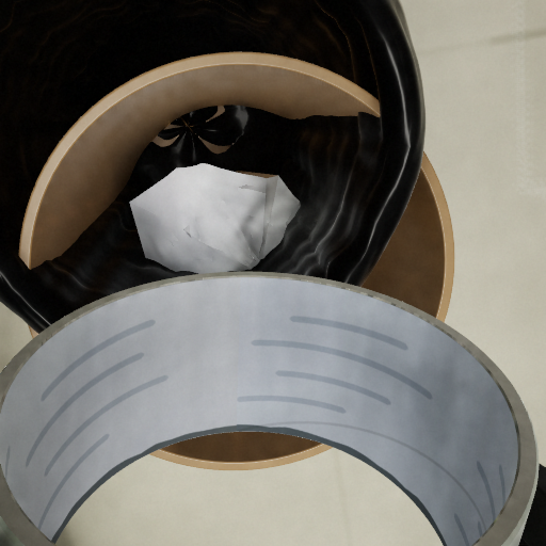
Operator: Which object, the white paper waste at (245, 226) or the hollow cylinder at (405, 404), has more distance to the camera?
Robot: the white paper waste
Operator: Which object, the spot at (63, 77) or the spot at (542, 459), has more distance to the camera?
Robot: the spot at (542, 459)
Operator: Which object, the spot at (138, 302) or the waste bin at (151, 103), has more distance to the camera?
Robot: the waste bin at (151, 103)
